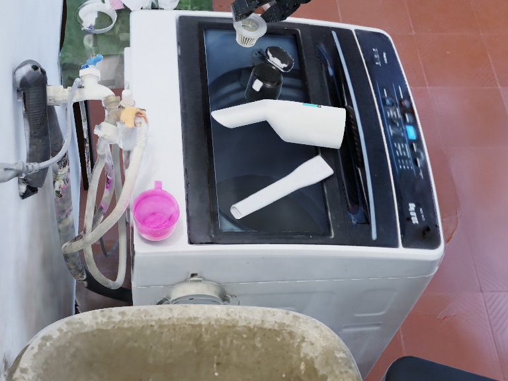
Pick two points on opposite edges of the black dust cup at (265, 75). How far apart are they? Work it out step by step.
Physical size ~ 6.4 cm
Endpoints: (252, 69), (282, 83)
Size in pixels = sqrt((282 - 252)**2 + (83 - 69)**2) = 33 px
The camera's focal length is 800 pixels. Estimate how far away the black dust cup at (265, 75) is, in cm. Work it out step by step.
Distance from the camera = focal length * physical size / size in pixels = 800 * 6.4 / 33 = 155.2 cm
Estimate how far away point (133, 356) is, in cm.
126.6
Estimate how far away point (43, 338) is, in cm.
121.5
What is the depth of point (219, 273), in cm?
142.1
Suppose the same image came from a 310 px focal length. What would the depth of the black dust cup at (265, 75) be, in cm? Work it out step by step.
Distance from the camera = focal length * physical size / size in pixels = 310 * 6.4 / 33 = 60.1 cm
